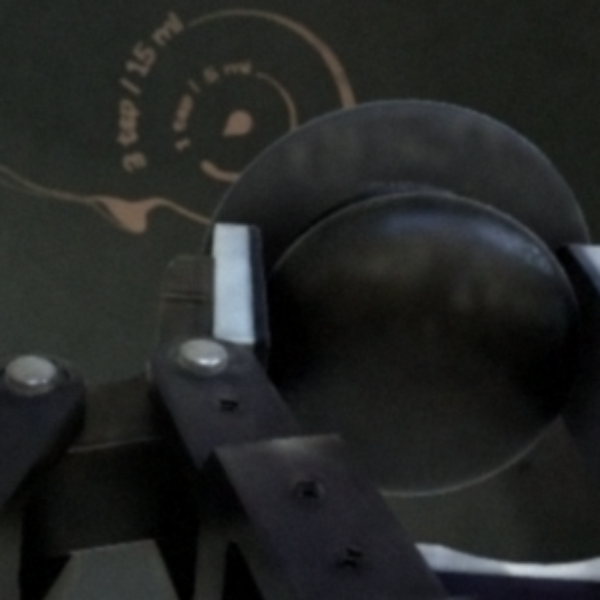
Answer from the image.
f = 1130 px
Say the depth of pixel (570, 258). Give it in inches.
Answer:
About 6.5 inches
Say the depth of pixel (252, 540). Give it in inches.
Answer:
About 3.7 inches
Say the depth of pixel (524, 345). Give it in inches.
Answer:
About 5.9 inches
